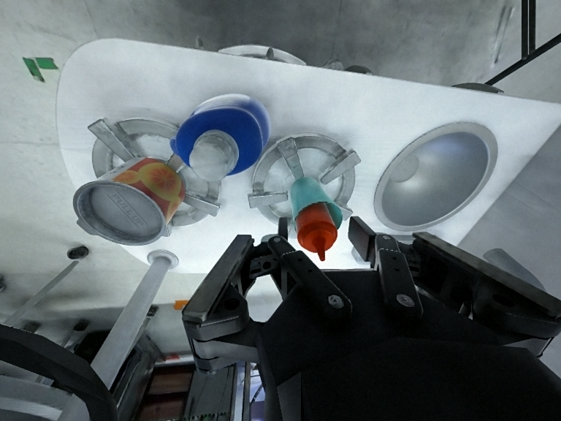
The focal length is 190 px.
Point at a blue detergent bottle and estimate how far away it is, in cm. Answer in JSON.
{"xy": [250, 136], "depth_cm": 11.9}
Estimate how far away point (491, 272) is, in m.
0.082
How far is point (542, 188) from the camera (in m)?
0.245
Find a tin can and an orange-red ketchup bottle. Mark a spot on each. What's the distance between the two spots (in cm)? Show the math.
Tin can: pixel (159, 183), depth ≈ 16.7 cm
Orange-red ketchup bottle: pixel (315, 240), depth ≈ 15.4 cm
Offset across the image ≈ 14.5 cm
Depth offset = 16.7 - 15.4 = 1.3 cm
Distance = √(offset across the image² + depth offset²) = √(14.5² + 1.3²) = 14.6 cm
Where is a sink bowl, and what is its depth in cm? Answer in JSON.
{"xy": [445, 160], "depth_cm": 29.3}
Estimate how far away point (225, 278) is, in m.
0.081
